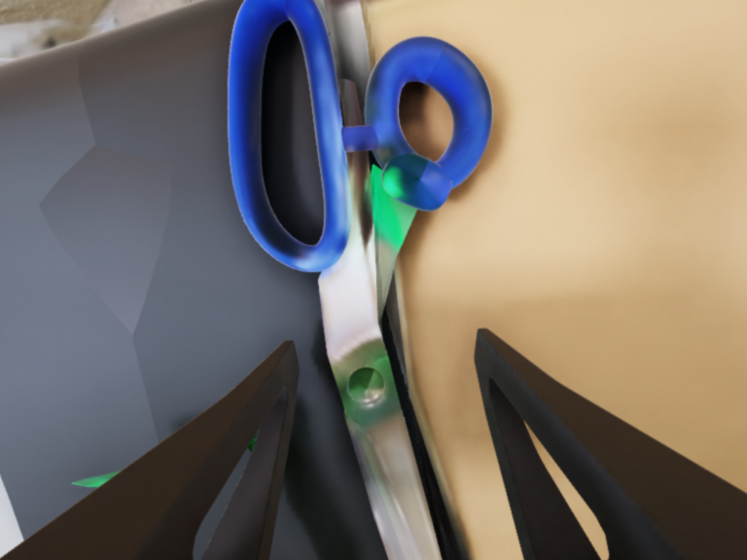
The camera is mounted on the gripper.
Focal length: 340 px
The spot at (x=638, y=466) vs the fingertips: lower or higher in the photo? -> Lower
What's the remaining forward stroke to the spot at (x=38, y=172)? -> 3.8 centimetres
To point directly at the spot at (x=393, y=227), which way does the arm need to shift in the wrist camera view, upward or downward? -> Up
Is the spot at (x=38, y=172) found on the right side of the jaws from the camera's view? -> No
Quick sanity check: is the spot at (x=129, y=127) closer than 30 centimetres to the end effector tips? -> Yes
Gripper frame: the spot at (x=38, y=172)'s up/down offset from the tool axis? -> Up 4.7 centimetres
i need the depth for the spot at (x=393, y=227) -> 11.3 centimetres
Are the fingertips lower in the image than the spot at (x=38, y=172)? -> Yes
